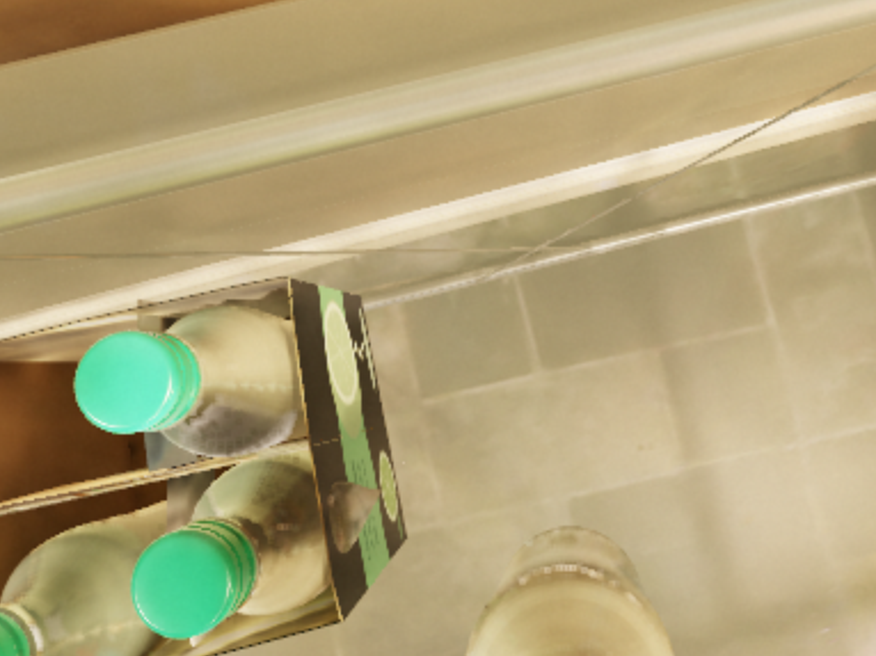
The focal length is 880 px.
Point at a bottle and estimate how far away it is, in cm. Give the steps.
Pixel: (600, 627)
Edge pixels: (473, 628), (663, 625)
Apparent span = √((663 - 473)² + (628 - 625)²) = 190 px
Physical span ≈ 4.2 cm
Depth = focal length × physical span / apparent span = 880 × 4.2 / 190 = 19.5 cm
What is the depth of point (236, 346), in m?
0.27
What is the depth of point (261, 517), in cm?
25.0
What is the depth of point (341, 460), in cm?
29.8
